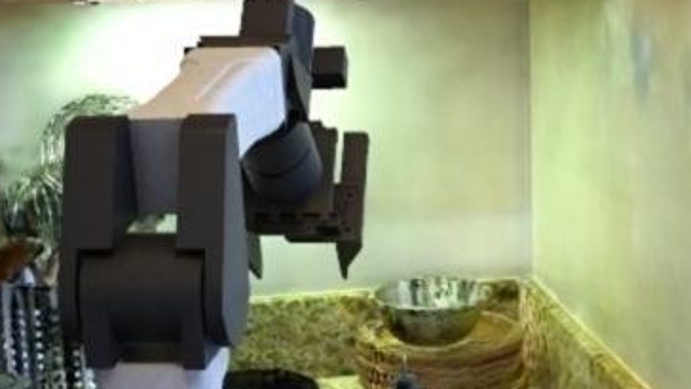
In the depth comparison of the small steel bowl at <447, 315> and the surface at <308, 50>, the closer one is the surface at <308, 50>.
Measured in 3D, the distance from the surface at <304, 192> to the small steel bowl at <447, 315> is 18 in.
Measured point to point, the surface at <221, 160> and the surface at <93, 95> are 36 in apart.
The depth of the surface at <145, 306> is 30 in.
The surface at <221, 160> lies at roughly 30 in from the camera.
From the viewpoint of this photo, the surface at <95, 150> is 30 in away.
The camera is separated from the surface at <93, 95> by 64 in.
The real-world distance between the surface at <331, 175> and the surface at <145, 306> is approximately 15 in.
